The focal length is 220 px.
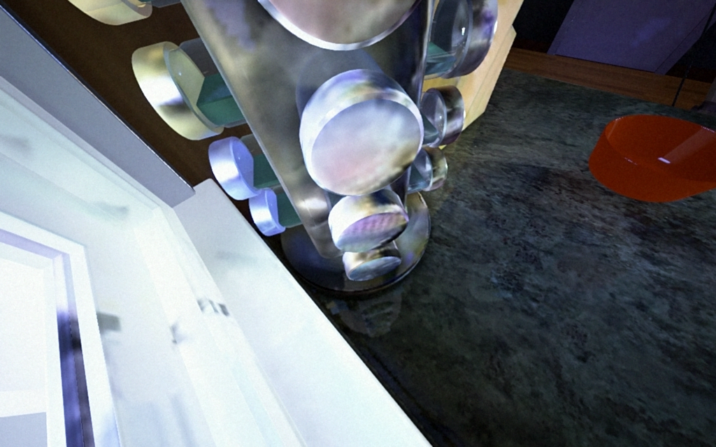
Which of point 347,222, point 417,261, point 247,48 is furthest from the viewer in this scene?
point 417,261

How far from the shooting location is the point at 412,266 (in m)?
0.225

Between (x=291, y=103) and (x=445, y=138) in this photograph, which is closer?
(x=291, y=103)

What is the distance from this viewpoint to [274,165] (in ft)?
0.424

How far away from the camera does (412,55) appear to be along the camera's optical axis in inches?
3.86

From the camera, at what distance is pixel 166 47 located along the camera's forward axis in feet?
0.354

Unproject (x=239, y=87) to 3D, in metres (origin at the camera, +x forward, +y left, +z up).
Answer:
(0.092, 0.050, 0.057)

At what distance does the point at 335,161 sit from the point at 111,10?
0.357ft

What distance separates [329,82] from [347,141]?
0.063ft

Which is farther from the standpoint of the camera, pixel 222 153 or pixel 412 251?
pixel 412 251

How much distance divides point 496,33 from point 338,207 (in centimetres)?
30.3

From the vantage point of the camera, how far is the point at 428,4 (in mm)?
87

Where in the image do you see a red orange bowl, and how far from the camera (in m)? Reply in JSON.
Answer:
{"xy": [666, 154], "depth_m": 0.280}

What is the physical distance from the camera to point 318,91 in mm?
72

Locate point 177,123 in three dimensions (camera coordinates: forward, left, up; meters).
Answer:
(0.116, 0.096, 0.053)

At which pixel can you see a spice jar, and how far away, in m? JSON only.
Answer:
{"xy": [371, 115], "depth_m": 0.069}

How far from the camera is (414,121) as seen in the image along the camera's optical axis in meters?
0.075

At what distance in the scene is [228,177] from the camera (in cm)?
15.2

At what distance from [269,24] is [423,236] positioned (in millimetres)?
212
